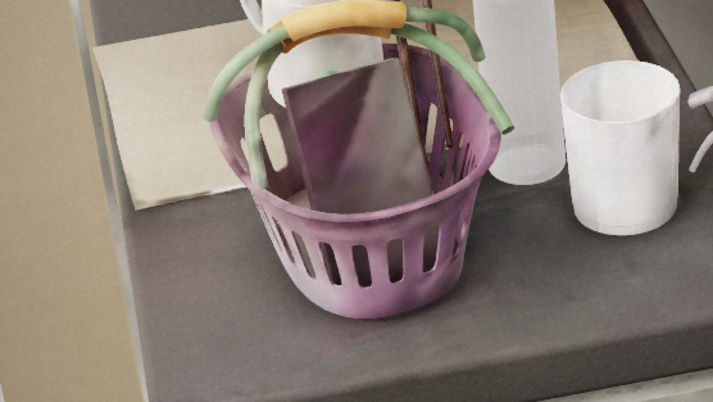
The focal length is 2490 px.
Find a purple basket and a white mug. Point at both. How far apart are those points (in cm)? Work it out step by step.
Purple basket: at (467, 109), depth: about 151.2 cm
White mug: at (634, 189), depth: about 149.7 cm
Difference in the image plane: about 11.0 cm
Depth difference = 151.2 - 149.7 = 1.5 cm
Straight-line distance = sqrt(difference in the image plane^2 + depth difference^2) = sqrt(11.0^2 + 1.5^2) = 11.1 cm
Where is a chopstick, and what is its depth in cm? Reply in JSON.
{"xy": [444, 118], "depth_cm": 152.3}
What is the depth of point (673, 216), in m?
1.529
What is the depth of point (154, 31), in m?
1.804
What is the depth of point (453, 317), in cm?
145.8
